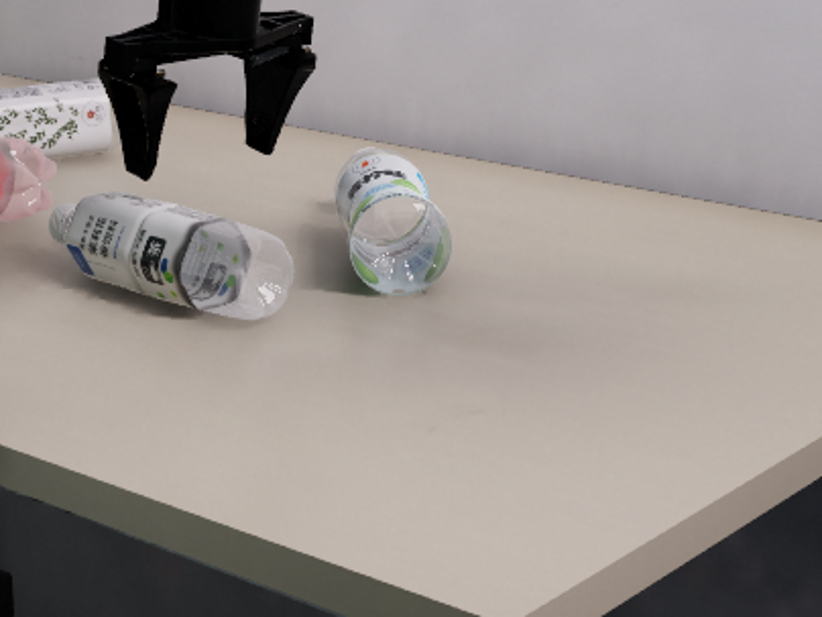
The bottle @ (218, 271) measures 0.06 meters across.
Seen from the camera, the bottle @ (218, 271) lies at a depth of 1.26 meters.
